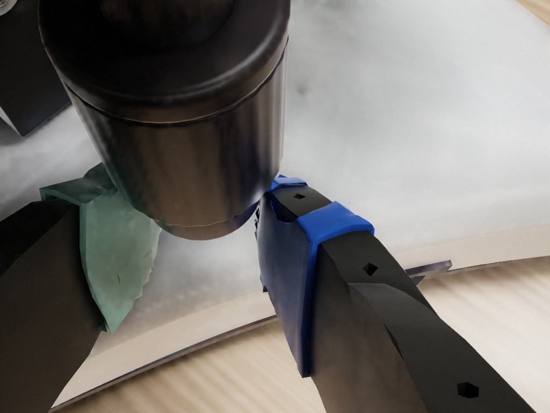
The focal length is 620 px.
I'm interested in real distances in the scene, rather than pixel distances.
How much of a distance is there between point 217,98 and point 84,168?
0.255ft

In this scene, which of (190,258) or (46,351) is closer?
(46,351)

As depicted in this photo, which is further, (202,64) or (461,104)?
(461,104)

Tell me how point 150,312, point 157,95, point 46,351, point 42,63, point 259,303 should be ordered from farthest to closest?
point 259,303
point 150,312
point 42,63
point 46,351
point 157,95

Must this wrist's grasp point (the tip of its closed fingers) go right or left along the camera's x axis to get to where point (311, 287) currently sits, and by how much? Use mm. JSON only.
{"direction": "right", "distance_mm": 19}

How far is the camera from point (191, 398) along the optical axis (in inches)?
7.09

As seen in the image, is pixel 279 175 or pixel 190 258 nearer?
pixel 279 175

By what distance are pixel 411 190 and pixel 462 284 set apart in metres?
0.056

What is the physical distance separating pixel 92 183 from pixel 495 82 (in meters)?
0.111

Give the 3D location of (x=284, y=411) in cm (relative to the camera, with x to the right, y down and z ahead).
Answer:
(0.3, 5.9, 17.9)

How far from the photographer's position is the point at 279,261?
10.1 centimetres

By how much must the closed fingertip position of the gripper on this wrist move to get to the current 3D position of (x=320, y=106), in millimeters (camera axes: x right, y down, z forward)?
(24, -18, 27)

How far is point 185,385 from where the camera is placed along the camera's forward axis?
0.182 meters

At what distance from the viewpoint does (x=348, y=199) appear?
15.1 cm

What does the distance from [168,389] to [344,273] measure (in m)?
0.115

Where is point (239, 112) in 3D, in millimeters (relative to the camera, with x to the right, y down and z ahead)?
(-4, -10, 67)

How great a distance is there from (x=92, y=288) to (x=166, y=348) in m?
0.067

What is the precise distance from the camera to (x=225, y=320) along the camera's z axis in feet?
0.535

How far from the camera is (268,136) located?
0.079 meters

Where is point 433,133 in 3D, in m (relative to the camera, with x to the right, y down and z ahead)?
(0.040, -0.018, 0.156)

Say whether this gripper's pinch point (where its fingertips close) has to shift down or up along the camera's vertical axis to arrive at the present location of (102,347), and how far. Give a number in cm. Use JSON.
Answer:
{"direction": "down", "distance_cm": 3.8}

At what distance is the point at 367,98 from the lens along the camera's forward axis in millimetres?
154

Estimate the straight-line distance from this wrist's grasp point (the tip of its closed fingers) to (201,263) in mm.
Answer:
26

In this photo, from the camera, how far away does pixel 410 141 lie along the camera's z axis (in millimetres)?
155

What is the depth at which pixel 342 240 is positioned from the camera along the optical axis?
8.7 centimetres

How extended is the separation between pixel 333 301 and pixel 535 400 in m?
0.124

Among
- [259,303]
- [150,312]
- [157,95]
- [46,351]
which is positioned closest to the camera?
[157,95]
